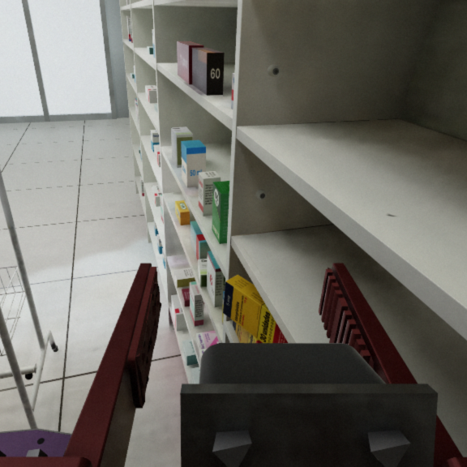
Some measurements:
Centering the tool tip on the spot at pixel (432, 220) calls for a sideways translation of 12.3 cm to the right.
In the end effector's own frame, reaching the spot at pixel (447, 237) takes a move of 12.1 cm to the right, 1.9 cm down and 7.1 cm forward.
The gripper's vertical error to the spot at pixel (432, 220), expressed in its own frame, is 2.0 cm down.
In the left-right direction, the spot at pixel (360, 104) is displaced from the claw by 16.3 cm to the right.
